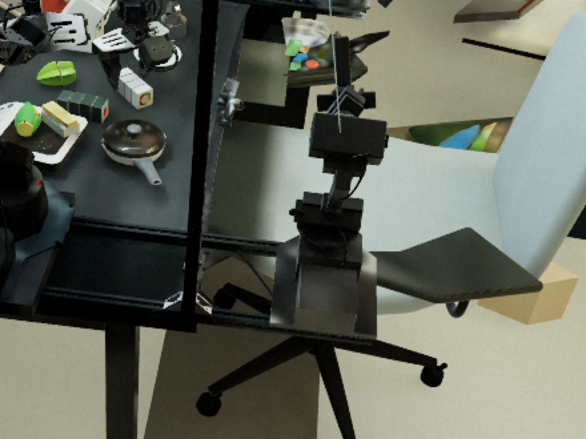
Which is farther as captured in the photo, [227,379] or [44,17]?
[227,379]

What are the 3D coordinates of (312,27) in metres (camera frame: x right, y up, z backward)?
(0.048, 0.480, -2.477)

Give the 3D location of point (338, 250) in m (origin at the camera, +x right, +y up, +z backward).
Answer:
(0.073, -0.050, -1.570)

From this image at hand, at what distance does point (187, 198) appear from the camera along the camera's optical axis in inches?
69.04

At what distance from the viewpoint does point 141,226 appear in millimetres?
1656

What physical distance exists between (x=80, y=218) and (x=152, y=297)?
0.666ft

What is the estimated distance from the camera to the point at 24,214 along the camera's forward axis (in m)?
1.54

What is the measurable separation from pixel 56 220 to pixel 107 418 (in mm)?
379

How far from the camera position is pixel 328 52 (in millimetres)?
2436

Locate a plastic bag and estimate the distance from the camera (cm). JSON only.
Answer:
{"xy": [305, 28], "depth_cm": 246.8}

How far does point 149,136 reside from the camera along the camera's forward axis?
1810 millimetres

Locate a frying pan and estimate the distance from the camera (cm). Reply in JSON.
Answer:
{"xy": [149, 172], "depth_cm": 173.9}

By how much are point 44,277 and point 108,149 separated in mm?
339

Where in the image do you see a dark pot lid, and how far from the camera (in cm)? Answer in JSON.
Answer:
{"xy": [120, 141], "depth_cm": 178.9}

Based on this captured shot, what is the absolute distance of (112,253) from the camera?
5.339 feet

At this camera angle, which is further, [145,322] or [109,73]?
[109,73]

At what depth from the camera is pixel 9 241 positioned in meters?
1.50

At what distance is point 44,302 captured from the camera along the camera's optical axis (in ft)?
4.99

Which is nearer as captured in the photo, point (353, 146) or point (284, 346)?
point (353, 146)

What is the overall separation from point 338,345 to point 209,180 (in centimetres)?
74.9
